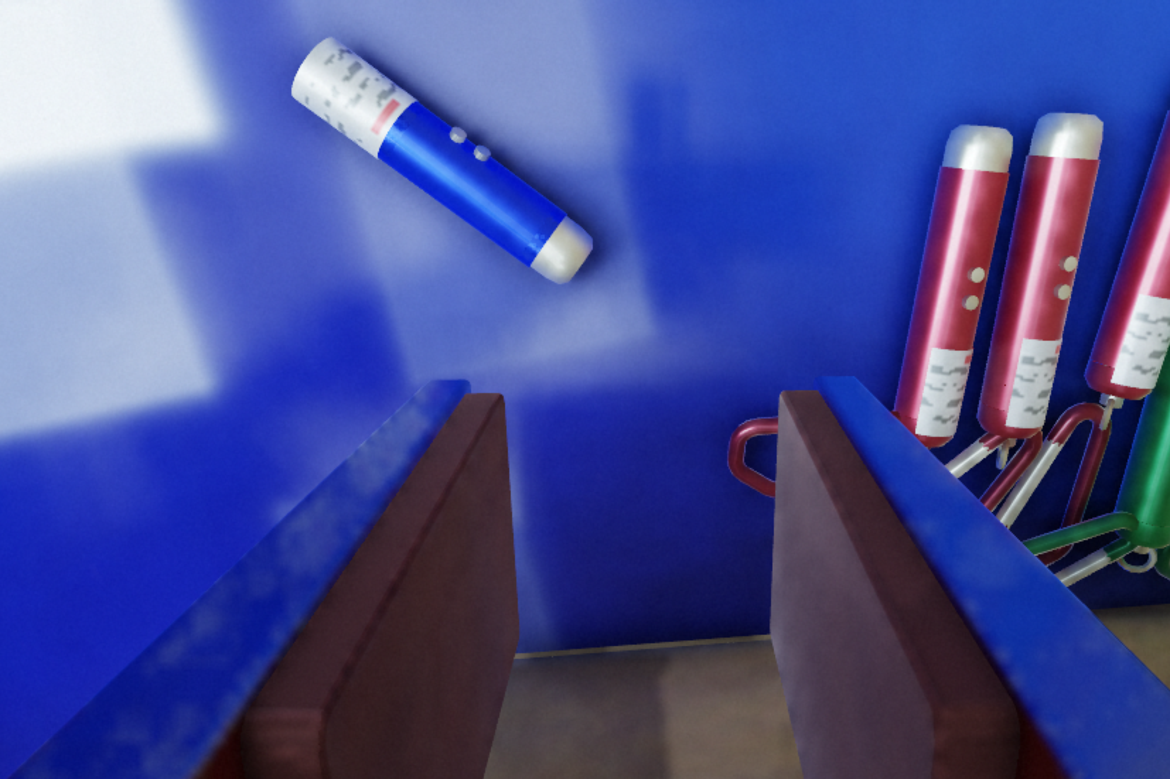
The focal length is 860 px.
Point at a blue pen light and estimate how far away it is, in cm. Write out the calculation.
Location: (439, 159)
Edges: (304, 61), (582, 261)
Span in the image = √((582 - 304)² + (261 - 61)²) = 342 px
Real span ≈ 6.1 cm
Distance from the camera = focal length · real span / span in the image = 860 · 6.1 / 342 = 15.3 cm
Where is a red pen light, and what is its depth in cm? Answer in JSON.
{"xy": [1037, 327], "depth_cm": 17.1}
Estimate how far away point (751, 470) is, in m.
0.193
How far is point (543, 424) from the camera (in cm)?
19.2
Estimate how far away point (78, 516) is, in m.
0.198
